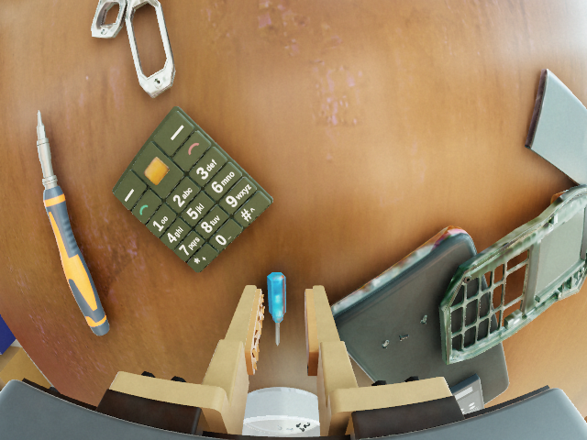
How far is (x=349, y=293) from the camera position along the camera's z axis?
4.97 inches

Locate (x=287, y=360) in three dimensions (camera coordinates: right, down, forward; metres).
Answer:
(-0.003, 0.076, 0.146)

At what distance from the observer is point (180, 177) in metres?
0.106

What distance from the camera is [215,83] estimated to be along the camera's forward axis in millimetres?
98

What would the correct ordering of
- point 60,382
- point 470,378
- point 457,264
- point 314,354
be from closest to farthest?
point 314,354 < point 457,264 < point 470,378 < point 60,382

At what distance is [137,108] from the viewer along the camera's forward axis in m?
0.100

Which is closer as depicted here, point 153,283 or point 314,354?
point 314,354

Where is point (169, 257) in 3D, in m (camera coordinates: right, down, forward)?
(-0.056, 0.017, 0.123)

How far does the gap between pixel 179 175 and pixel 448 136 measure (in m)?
0.109

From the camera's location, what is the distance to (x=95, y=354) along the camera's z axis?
149mm

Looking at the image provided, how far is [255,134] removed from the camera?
0.105m

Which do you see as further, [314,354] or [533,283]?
[533,283]

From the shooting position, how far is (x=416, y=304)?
0.116 m

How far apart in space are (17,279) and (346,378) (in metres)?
0.206

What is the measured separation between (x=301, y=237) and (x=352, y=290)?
0.036m

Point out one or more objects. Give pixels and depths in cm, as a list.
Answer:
- dark green keypad (182,167): 10.5 cm
- small blue screwdriver (274,285): 12.0 cm

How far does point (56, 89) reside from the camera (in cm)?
9.4

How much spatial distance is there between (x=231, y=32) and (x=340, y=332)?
0.129 m
